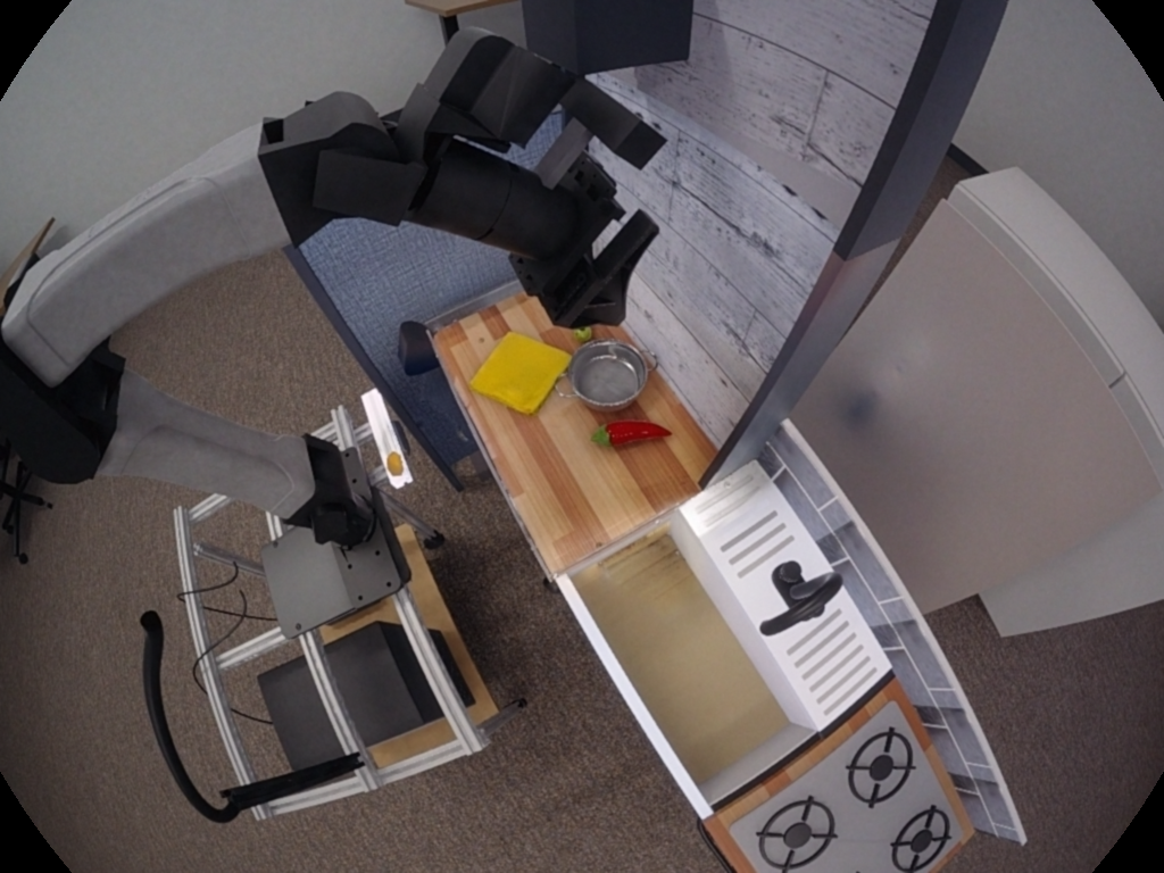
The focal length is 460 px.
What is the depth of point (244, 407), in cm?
125.2
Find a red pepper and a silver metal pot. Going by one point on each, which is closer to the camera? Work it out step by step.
Red pepper: at (618, 434), depth ≈ 53.7 cm
Silver metal pot: at (595, 366), depth ≈ 60.8 cm
Depths: 53.7 < 60.8
Answer: red pepper
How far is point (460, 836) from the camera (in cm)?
73.8
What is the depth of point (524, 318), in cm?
65.3
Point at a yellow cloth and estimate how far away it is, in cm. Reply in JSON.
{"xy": [516, 365], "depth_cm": 61.1}
